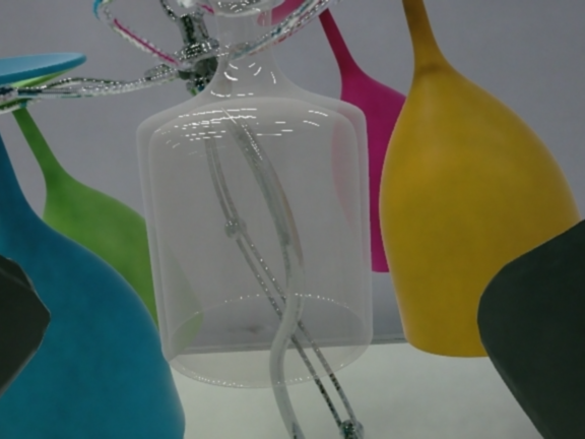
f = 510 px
[request] Please determine whether the clear wine glass at (278, 150) is closer to the camera than the silver wine glass rack at (191, 62).
[reply] Yes
[request] Tell me how far into the scene the point at (58, 83) sits, measured from the camera. Roughly is fine. Answer in a sentence.
[reply] From the lens, the point at (58, 83) is about 30 cm away.
[request] What is the distance between the camera and the point at (90, 432)? Roughly is fine. Answer in a sentence.
[reply] The image puts the point at (90, 432) at a depth of 18 cm.
[request] Please report the distance between the lens and the point at (513, 297). Roughly is fine. Answer in a sentence.
[reply] As far as I can tell, the point at (513, 297) is 9 cm from the camera.
[request] Taking the point at (472, 104) as the reference, how far behind it is the point at (556, 79) in depth? Roughly is fine. Answer in a sentence.
[reply] Taking the point at (472, 104) as the reference, the point at (556, 79) is farther away by 25 cm.
[request] how far away is the point at (500, 281) from the camera in this shot
Roughly is fine. Answer in a sentence.
[reply] The distance between the camera and the point at (500, 281) comes out to 9 cm.
[request] What's the camera's distance to the point at (178, 48)? Roughly is fine. Answer in a sentence.
[reply] The estimated depth of the point at (178, 48) from the camera is 53 cm.
[request] Compute the norm of the vector from the clear wine glass at (278, 150) to the silver wine glass rack at (191, 62). Roughly is fine. Answer in a sentence.
[reply] From the clear wine glass at (278, 150) to the silver wine glass rack at (191, 62) it is 11 cm.
